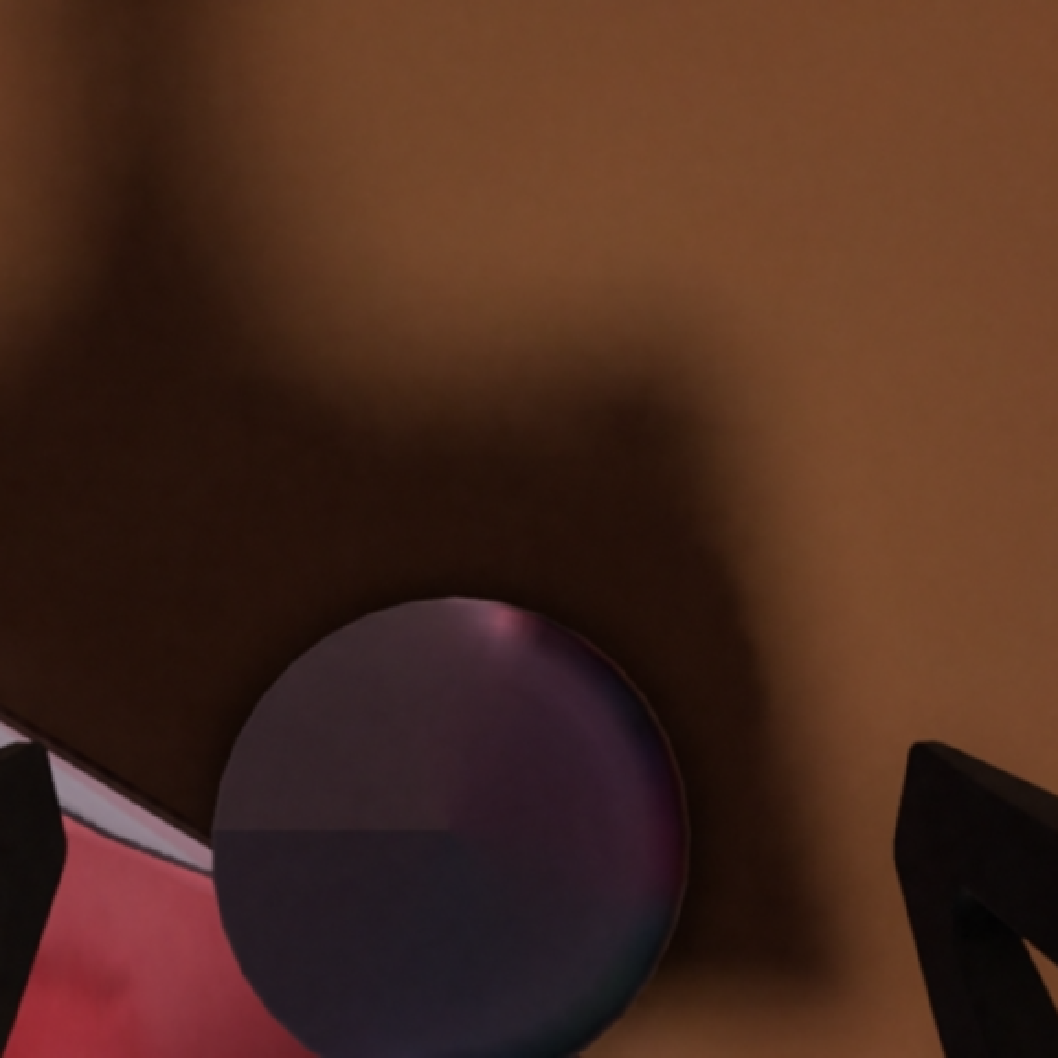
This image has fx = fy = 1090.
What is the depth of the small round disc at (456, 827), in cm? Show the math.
Actual span ≈ 5.4 cm
Opposite edges: (213, 827), (688, 827)
Span in pixels = 688 − 213 = 475 px
Depth = focal length × actual span ÷ span in pixels = 1090 × 5.4 ÷ 475 = 12.4 cm
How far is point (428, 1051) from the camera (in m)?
0.12
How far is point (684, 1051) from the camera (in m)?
0.13
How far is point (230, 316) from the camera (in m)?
0.16
